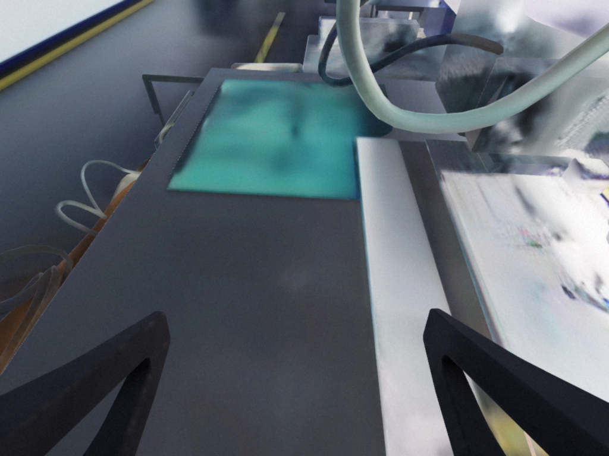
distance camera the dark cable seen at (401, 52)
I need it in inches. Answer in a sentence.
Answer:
The dark cable seen at (401, 52) sits 18.4 inches from the camera.
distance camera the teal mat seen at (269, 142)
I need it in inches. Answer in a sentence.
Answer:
The teal mat seen at (269, 142) sits 21.5 inches from the camera.
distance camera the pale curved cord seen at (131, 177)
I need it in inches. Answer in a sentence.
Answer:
The pale curved cord seen at (131, 177) sits 44.3 inches from the camera.
